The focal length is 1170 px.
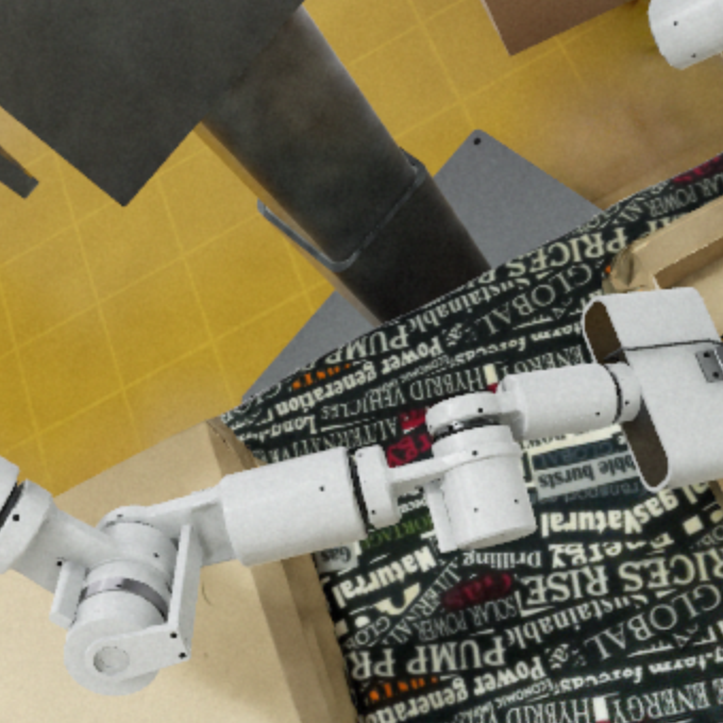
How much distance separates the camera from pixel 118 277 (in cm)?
236.0

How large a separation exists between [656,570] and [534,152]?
1206 mm

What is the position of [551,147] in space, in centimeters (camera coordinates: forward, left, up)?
(210.4, -33.8, 38.0)

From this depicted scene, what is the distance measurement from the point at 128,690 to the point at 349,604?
0.367 m

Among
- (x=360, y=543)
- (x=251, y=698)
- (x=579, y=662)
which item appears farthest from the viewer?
(x=360, y=543)

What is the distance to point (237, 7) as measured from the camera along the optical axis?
830mm

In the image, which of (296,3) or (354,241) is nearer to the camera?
(296,3)

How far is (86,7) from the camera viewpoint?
0.740 m

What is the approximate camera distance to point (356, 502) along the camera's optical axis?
872mm

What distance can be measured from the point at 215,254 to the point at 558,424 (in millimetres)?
1497

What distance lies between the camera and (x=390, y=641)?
109.7cm

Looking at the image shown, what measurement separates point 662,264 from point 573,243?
11.0 centimetres

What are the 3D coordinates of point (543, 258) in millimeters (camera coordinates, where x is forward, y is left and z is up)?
(1176, -181, 102)

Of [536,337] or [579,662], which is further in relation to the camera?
[536,337]

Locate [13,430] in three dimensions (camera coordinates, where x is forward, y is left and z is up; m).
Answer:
(2.329, 0.697, -0.139)

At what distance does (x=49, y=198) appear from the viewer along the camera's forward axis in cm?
249.4

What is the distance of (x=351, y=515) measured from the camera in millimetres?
843

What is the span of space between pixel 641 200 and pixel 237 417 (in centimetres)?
46.7

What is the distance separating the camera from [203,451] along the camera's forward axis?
107.4cm

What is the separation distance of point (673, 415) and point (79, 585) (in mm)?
453

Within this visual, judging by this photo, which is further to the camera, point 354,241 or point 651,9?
point 354,241

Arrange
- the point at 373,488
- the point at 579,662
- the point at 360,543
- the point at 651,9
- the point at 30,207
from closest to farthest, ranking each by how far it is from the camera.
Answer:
the point at 373,488
the point at 651,9
the point at 579,662
the point at 360,543
the point at 30,207

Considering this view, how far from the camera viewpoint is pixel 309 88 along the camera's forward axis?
0.975 m
